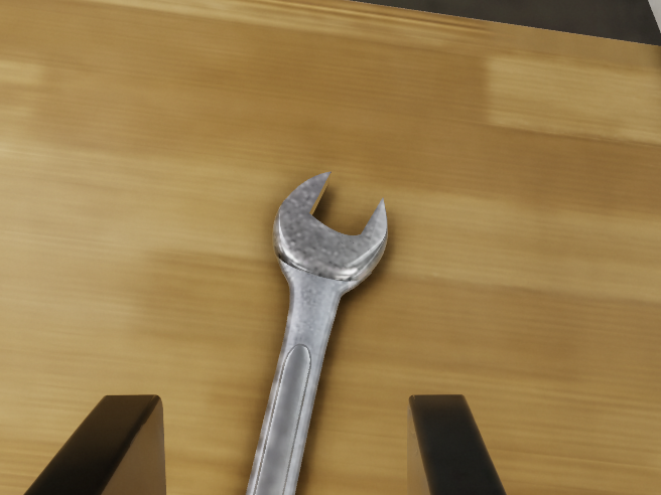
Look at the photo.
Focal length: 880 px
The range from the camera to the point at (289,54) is 268 millimeters.
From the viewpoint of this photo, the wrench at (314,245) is 228 millimeters away.
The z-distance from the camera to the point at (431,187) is 250 millimeters.
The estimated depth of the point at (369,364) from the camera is 222 millimeters.
